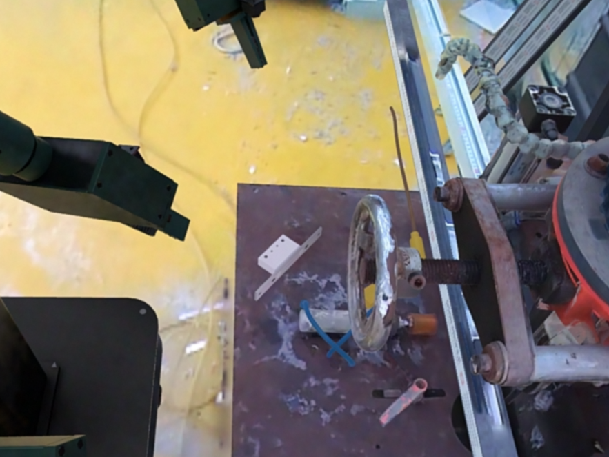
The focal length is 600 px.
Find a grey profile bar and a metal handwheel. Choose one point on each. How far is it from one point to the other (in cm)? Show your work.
Grey profile bar: pixel (527, 7), depth ≈ 192.1 cm
Metal handwheel: pixel (401, 271), depth ≈ 41.6 cm
Difference across the image ≈ 100.3 cm
Depth difference = 192.1 − 41.6 = 150.5 cm
Distance = √(difference across the image² + depth difference²) = √(100.3² + 150.5²) = 180.9 cm
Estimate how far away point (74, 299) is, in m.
1.192
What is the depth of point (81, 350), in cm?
113.5
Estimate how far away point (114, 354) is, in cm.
113.9
